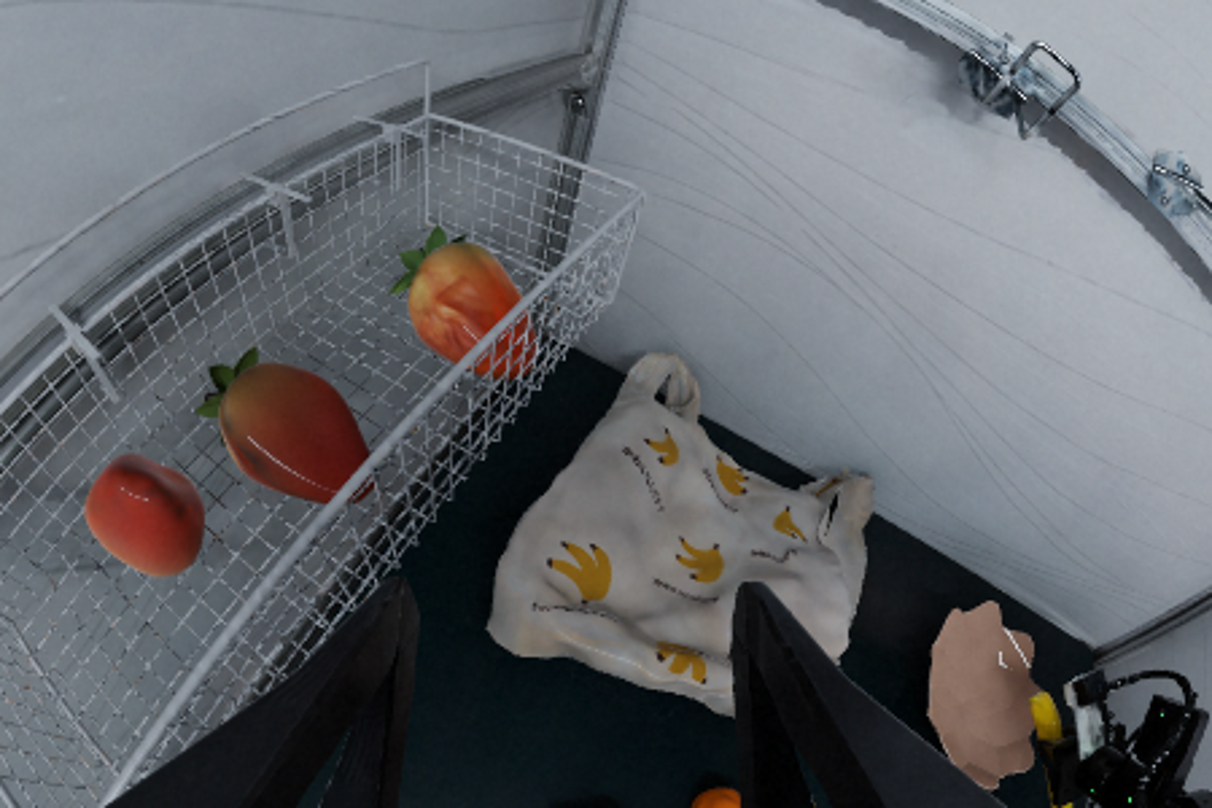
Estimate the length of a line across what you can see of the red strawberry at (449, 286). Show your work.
True size ≈ 5.2 cm
Opposite edges: (412, 324), (487, 249)
Size in the image = √((487 − 412)² + (324 − 249)²) = 106 px
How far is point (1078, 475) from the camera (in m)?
0.483
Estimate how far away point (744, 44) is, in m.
0.384
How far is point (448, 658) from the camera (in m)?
0.487
